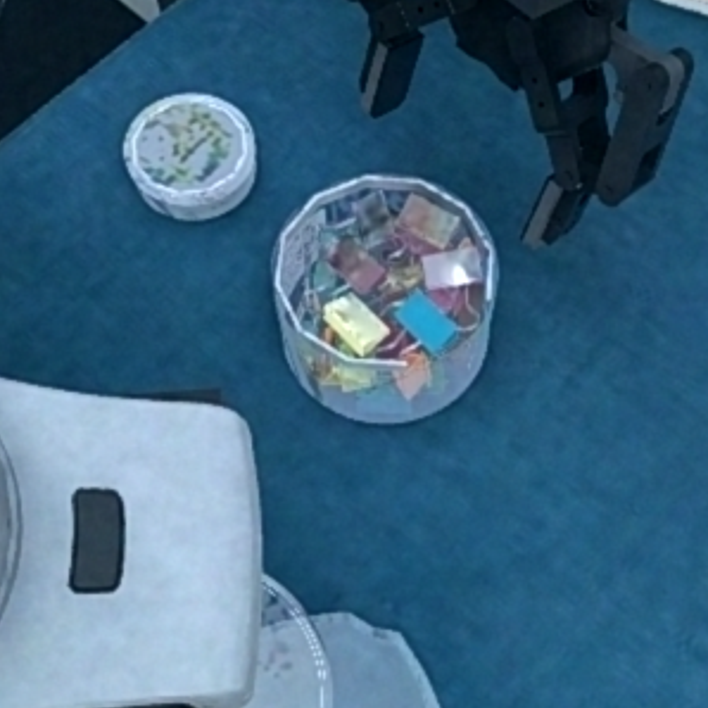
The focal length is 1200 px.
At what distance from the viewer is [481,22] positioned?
45.0 cm

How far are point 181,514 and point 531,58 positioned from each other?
9.76 inches

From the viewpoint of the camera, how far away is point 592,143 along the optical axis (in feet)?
1.518

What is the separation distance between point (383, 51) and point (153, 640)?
0.315 metres

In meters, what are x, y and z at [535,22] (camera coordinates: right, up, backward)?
(0.065, 0.119, -0.426)

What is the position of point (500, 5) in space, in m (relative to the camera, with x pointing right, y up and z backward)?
(0.054, 0.128, -0.440)

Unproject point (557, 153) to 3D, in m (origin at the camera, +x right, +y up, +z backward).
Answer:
(0.077, 0.077, -0.452)

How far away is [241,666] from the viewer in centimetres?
24.3

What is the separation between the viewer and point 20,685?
23.1 centimetres

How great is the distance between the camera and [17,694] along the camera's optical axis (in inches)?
9.06

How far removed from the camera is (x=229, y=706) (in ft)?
0.812

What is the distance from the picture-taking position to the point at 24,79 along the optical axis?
55.69 inches

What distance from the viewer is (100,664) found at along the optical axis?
0.235 meters

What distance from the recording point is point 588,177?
1.488 ft

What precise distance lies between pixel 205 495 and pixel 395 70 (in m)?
0.295
